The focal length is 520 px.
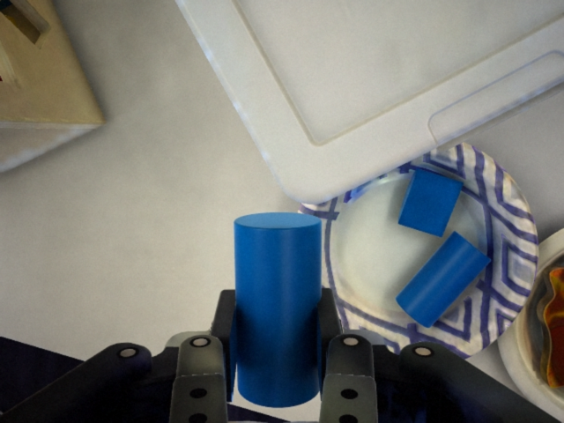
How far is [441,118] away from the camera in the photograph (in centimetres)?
22.6

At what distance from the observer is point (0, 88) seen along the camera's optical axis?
0.27 metres

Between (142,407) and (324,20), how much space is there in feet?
0.56

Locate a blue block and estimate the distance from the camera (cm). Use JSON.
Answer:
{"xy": [283, 278], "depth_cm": 16.3}

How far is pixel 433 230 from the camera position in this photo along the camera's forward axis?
1.117ft

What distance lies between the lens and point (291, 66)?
0.23 m

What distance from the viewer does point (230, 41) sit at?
0.23 metres

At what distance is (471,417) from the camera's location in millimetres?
118

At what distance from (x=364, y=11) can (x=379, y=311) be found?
0.691 feet

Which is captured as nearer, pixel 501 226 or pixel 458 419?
pixel 458 419

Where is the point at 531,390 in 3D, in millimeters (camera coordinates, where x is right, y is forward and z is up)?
(167, 349, -120)

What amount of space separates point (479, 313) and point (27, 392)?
1272 mm

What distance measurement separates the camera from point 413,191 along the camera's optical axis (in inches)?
13.19

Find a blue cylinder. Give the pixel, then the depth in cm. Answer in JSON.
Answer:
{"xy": [413, 299], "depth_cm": 33.7}

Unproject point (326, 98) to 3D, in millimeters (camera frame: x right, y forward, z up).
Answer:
(20, 233, 50)

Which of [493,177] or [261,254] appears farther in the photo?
[493,177]

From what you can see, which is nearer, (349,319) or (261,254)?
(261,254)

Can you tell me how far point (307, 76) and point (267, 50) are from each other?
2.1 centimetres

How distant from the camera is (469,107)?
0.733ft
